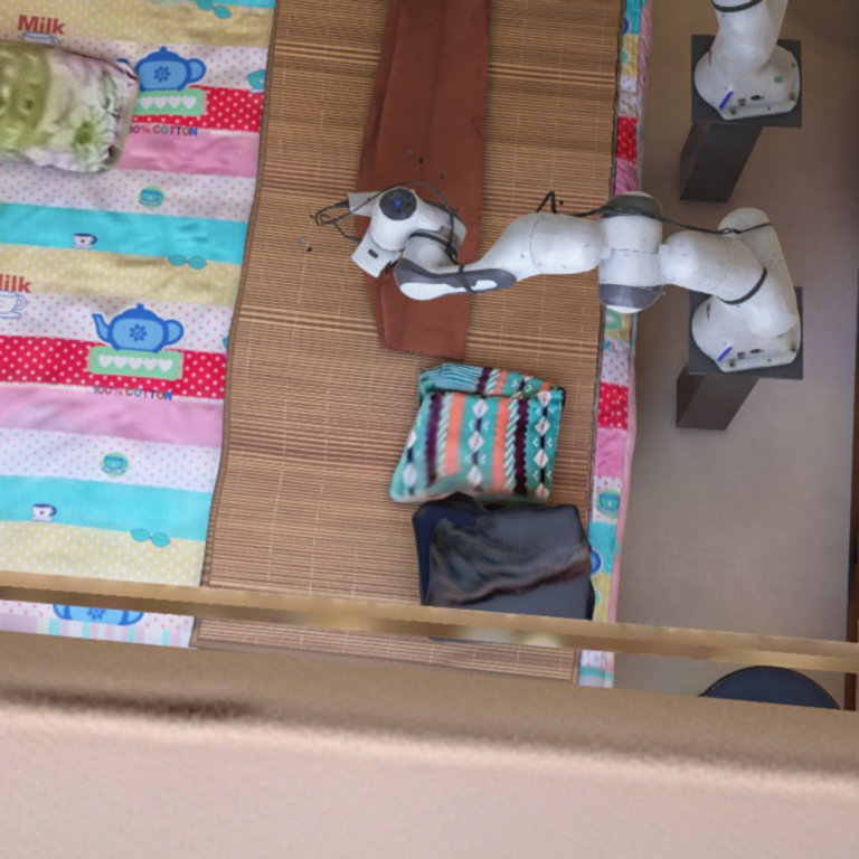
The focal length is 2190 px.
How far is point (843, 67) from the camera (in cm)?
530.8
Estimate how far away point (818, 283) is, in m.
5.150
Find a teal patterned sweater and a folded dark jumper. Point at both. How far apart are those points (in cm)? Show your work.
Teal patterned sweater: at (497, 449), depth ≈ 435.6 cm
Folded dark jumper: at (460, 508), depth ≈ 422.6 cm
Offset in the image plane ≈ 13.6 cm
Depth offset = 435.6 − 422.6 = 13.0 cm
Straight-line distance = √(offset in the image plane² + depth offset²) = √(13.6² + 13.0²) = 18.8 cm
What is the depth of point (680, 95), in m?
5.266
